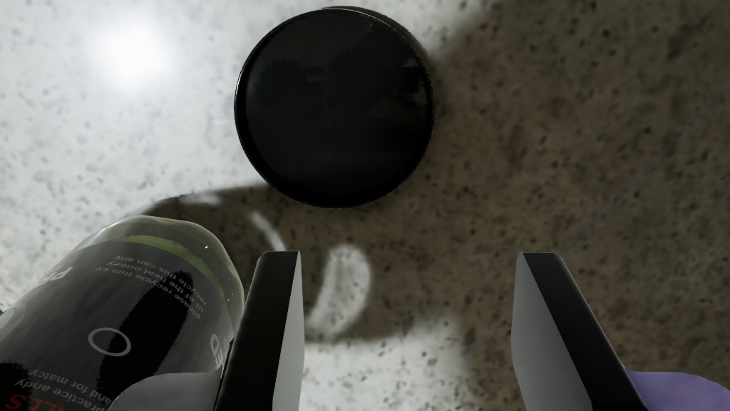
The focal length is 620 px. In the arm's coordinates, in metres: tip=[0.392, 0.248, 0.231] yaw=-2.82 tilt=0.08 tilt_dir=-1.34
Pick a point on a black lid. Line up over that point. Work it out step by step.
Black lid: pixel (348, 91)
Spot straight below the gripper: (382, 121)
Error right in the picture ~ -0.013 m
Error up in the picture ~ 0.013 m
Picture right, in the arm's axes = (cos(yaw), sin(yaw)) = (cos(-2.82), sin(-2.82)) = (-0.949, -0.316)
Picture up, in the arm's axes = (-sin(yaw), cos(yaw)) = (0.316, -0.949)
Move = error right * picture right + error up * picture up = -0.013 * (-0.949, -0.316) + 0.013 * (0.316, -0.949) = (0.016, -0.008) m
Goal = tip + move = (0.392, 0.248) + (0.016, -0.008) = (0.408, 0.240) m
Distance to move = sqrt(0.016**2 + (-0.008)**2) = 0.018 m
Lined up to begin with (within 0.02 m)? 0.018 < 0.02, so yes
